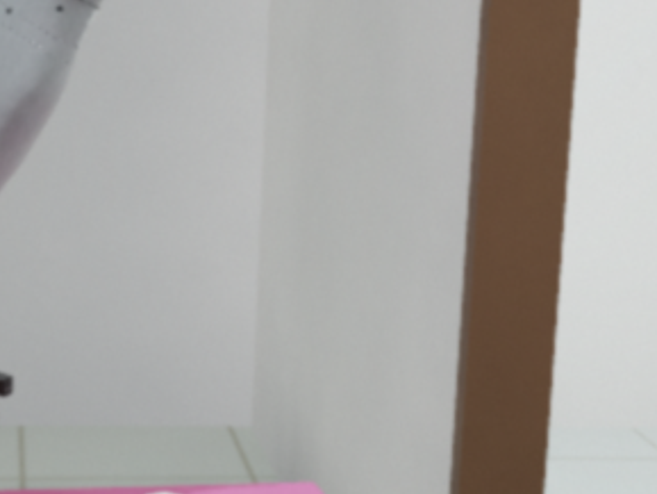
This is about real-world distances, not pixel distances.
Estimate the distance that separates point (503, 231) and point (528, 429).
Around 0.7 feet
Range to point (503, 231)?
Around 6.7 feet
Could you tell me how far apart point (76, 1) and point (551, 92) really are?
Around 2.3 feet
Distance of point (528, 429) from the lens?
Around 6.9 feet
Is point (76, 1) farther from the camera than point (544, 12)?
No
